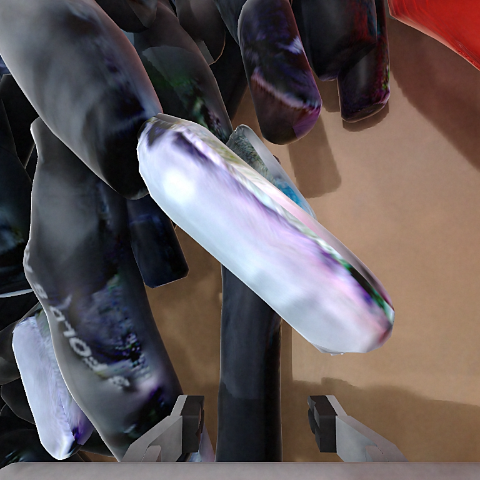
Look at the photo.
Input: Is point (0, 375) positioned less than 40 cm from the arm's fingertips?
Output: yes
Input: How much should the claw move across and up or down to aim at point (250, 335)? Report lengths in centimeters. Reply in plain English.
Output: The planar move that aligns the end effector with point (250, 335) is 0.3 cm left and 3.8 cm up.
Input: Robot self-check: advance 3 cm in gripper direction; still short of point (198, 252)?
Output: yes
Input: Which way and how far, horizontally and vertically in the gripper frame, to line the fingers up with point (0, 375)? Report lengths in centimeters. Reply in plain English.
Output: The in-plane displacement from the gripper axis to point (0, 375) amounts to 23.4 cm left and 2.3 cm down.
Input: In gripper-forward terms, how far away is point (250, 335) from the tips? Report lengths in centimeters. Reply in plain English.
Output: Depth-wise, along the approach, point (250, 335) lies in front of the fingers by 0.6 cm.
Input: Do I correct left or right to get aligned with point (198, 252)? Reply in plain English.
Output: In the photo, point (198, 252) is found to the left of the gripper.
